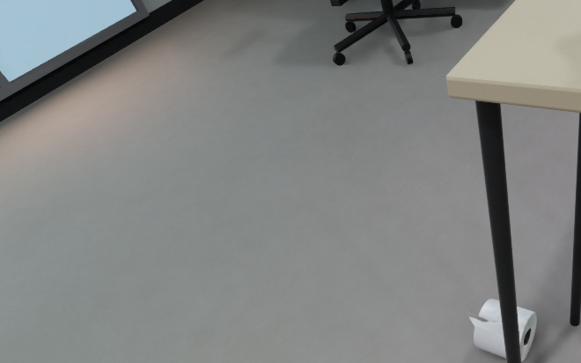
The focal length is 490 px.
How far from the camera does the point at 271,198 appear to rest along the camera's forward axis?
1.789 meters

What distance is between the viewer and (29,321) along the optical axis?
5.674ft

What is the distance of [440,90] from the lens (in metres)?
1.966

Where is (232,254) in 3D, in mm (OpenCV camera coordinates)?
(-173, 236, 1626)

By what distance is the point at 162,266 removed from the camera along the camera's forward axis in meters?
1.706

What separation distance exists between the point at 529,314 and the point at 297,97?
1606 millimetres

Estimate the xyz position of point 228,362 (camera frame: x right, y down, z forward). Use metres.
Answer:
(-0.155, 0.469, 1.288)

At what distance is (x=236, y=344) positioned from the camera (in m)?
1.326

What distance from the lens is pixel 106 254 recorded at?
1.876 meters

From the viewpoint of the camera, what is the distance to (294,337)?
1267mm

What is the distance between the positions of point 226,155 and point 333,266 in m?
0.876

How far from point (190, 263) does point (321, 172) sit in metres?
0.541

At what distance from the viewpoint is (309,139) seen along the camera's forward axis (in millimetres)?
2013

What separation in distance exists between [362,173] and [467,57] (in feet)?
4.270

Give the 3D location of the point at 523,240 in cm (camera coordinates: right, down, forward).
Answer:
(62.4, 15.3, 122.4)

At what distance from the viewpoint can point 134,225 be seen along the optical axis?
195.7 cm
